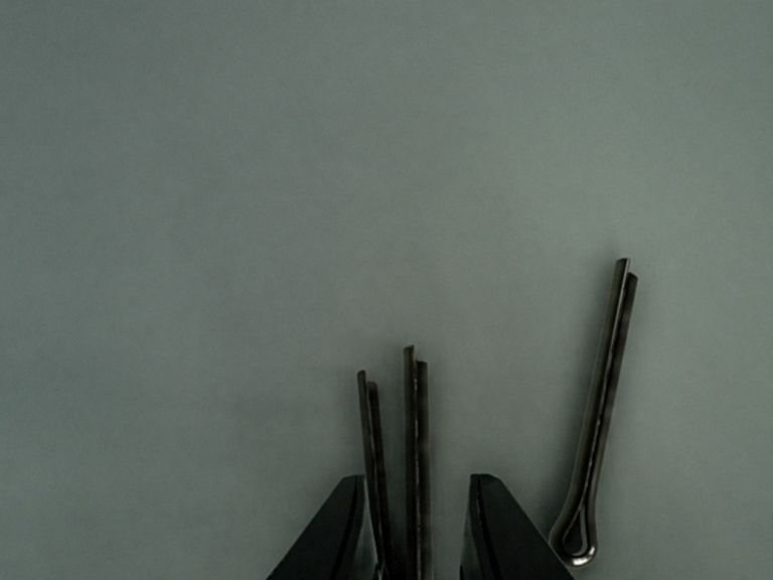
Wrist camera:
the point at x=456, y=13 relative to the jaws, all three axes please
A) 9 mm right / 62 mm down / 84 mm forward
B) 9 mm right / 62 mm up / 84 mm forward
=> B) 9 mm right / 62 mm up / 84 mm forward
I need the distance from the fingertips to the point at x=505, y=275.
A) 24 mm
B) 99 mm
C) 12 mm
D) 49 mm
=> D) 49 mm
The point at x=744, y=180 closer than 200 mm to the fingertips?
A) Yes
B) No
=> A) Yes
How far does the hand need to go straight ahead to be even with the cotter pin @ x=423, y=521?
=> 9 mm
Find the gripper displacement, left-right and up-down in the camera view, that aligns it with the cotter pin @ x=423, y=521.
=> 2 mm right / 10 mm down
